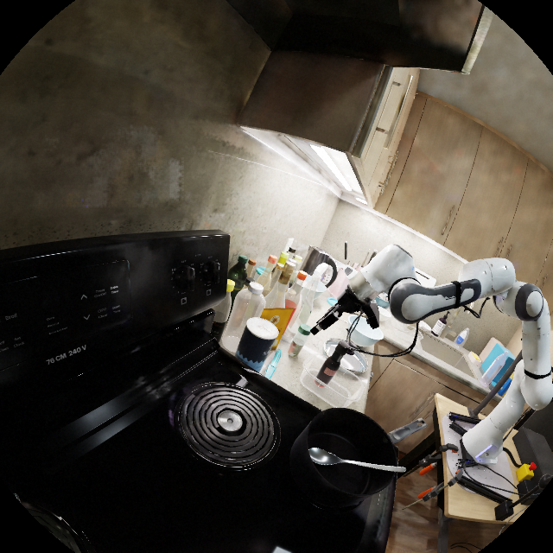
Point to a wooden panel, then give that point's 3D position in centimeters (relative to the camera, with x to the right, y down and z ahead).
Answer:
(498,181), at (141.1, -60.2, 93.6)

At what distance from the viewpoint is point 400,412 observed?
1198 mm

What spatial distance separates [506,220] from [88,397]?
1.996 meters

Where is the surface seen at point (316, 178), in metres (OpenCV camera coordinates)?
(0.196, -0.478, 1.070)

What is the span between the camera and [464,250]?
1137 millimetres

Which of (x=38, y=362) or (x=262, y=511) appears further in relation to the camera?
(x=262, y=511)

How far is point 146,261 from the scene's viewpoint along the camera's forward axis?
0.319 meters

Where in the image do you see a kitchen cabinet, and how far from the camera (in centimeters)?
(382, 130), 38.1 centimeters

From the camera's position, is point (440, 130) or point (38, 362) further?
point (440, 130)

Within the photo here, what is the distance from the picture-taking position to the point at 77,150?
212 mm

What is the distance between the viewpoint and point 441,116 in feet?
3.295

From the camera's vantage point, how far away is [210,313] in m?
0.551

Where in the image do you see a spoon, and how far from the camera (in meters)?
(320, 458), 0.353 meters

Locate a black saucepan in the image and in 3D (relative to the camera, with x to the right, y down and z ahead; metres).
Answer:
(357, 445), at (0.175, 0.367, 0.399)

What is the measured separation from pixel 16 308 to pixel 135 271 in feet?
0.601

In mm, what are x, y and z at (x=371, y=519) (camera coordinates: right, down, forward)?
(178, 453, 242)

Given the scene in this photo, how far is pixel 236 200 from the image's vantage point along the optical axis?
0.630 metres

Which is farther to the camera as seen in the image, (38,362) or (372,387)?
(372,387)

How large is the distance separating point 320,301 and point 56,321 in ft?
3.930

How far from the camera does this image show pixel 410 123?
3.650 ft

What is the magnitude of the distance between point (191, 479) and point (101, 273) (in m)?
0.340
